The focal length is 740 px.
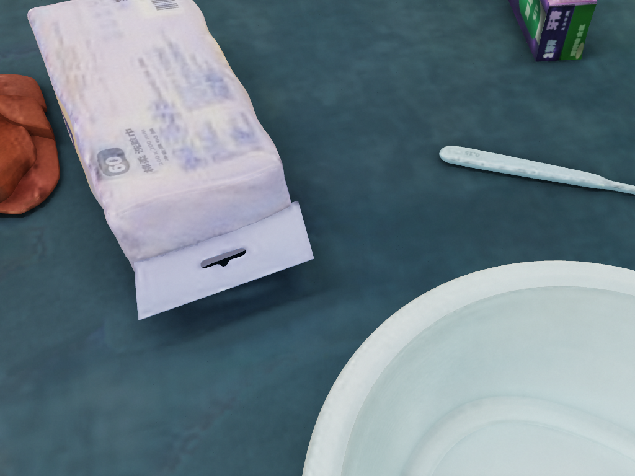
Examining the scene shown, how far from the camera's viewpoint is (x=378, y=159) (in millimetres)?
536

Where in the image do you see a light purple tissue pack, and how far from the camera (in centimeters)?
[154,152], 44.3 centimeters

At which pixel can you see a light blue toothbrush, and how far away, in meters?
(501, 165), 0.522 meters

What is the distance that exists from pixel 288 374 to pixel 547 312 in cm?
15.3

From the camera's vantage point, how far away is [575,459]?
40.3 centimetres

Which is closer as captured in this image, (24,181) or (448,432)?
(448,432)

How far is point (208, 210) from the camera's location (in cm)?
43.5

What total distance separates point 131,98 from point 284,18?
0.680 feet

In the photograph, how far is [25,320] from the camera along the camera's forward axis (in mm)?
459

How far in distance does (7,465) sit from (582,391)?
319mm

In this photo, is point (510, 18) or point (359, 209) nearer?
point (359, 209)

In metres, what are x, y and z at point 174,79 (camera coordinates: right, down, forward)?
(-0.093, -0.103, 0.480)

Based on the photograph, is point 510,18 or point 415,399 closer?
point 415,399

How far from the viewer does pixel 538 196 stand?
0.516m

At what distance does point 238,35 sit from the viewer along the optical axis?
0.616m

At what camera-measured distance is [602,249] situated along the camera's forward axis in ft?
1.607

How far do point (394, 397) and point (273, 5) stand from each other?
401 mm

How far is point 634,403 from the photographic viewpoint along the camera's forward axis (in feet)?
1.311

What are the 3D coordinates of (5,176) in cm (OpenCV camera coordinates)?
(-21.0, -4.1, 49.6)
